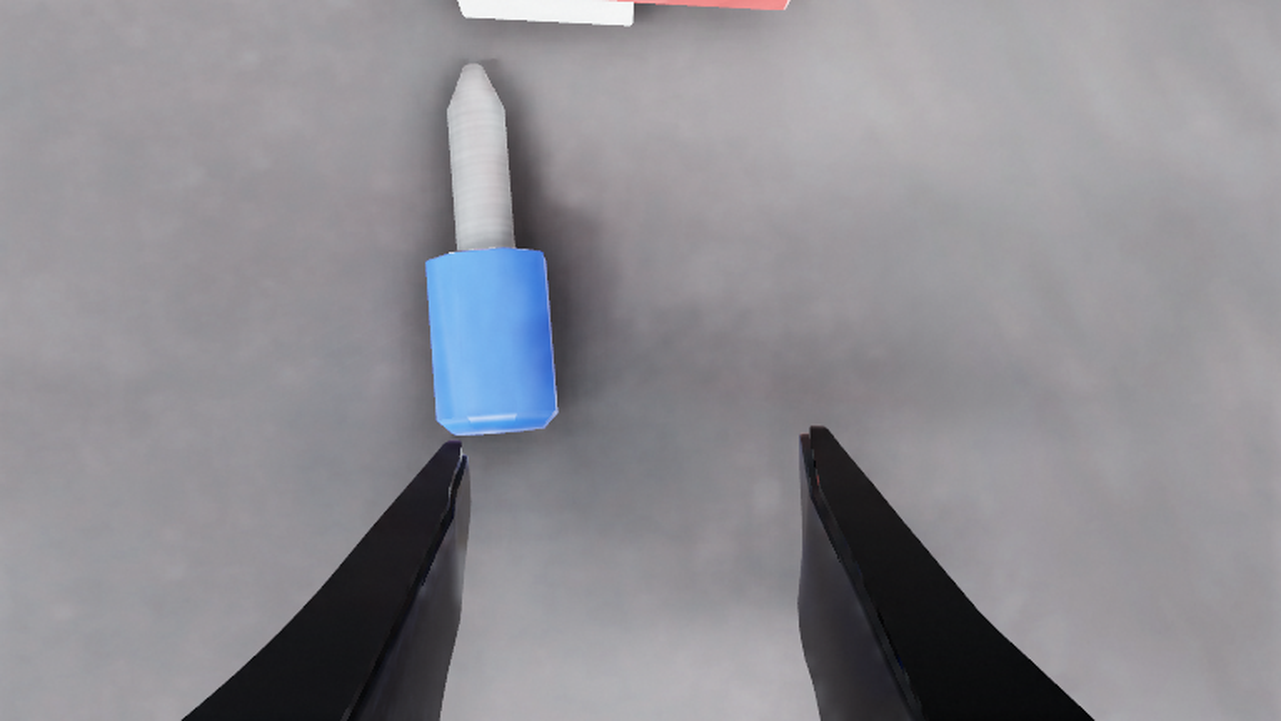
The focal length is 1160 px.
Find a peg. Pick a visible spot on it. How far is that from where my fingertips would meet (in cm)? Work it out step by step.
Where the fingertips would meet: at (630, 469), depth ≈ 14.2 cm
Peg: at (492, 314), depth ≈ 15.3 cm
Forward = object depth - fingertip depth = 15.3 - 14.2 = 1.1 cm
Right of the fingertips ≈ -1.8 cm
Down from the fingertips ≈ -1.9 cm
Total distance = sqrt(forward^2 + right^2 + down^2) = sqrt(1.1^2 + (-1.8)^2 + (-1.9)^2) = 2.8 cm
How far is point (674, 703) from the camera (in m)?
0.18
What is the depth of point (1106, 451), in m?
0.17
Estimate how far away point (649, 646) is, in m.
0.18
